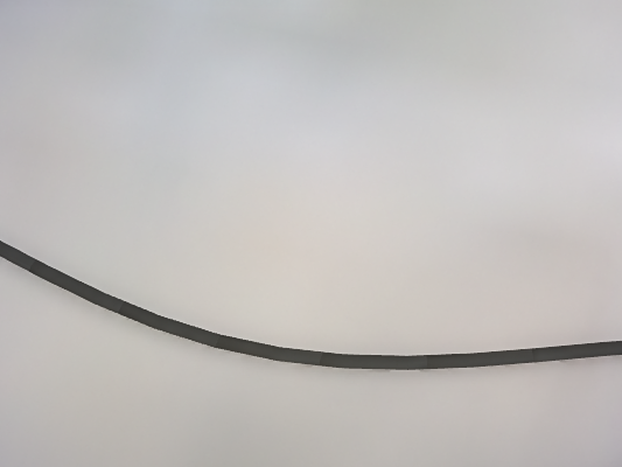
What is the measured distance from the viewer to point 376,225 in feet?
2.09

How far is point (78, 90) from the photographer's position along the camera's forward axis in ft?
2.19

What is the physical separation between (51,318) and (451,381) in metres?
0.14

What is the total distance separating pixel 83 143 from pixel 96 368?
0.307 feet

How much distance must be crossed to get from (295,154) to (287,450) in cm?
11.8

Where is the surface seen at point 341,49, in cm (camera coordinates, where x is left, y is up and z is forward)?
(-1.2, 7.0, 67.8)

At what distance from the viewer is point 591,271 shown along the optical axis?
0.63 meters

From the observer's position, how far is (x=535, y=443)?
0.59m

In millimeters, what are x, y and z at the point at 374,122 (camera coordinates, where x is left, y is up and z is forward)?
(-24, 42, 661)

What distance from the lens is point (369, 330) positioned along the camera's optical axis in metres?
0.61

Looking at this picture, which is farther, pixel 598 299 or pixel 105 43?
pixel 105 43

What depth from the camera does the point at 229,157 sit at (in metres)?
0.65

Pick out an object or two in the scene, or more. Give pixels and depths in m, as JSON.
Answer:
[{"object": "dark grey strip", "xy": [579, 350], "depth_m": 0.610}]

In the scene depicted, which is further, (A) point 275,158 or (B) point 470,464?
(A) point 275,158

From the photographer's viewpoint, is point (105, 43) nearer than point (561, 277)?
No

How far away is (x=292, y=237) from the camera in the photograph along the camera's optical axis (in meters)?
0.64

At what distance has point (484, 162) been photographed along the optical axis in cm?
65.2

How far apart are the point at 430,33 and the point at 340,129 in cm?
5.7
